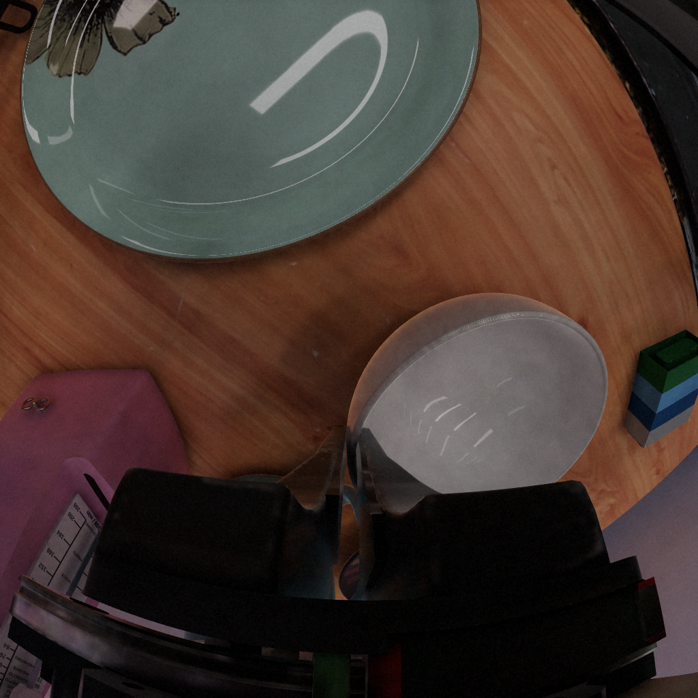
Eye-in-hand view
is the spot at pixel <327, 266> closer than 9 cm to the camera no
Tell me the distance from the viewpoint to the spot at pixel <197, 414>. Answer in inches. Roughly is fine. It's 8 in away.
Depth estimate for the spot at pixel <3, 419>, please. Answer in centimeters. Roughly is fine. Estimated at 13 cm.
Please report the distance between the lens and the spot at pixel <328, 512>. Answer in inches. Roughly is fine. The depth is 3 in.
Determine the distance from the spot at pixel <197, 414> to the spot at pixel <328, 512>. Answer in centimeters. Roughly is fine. It's about 15 cm.
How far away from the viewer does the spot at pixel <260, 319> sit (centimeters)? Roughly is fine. The spot at pixel <260, 319> sits about 17 cm away.
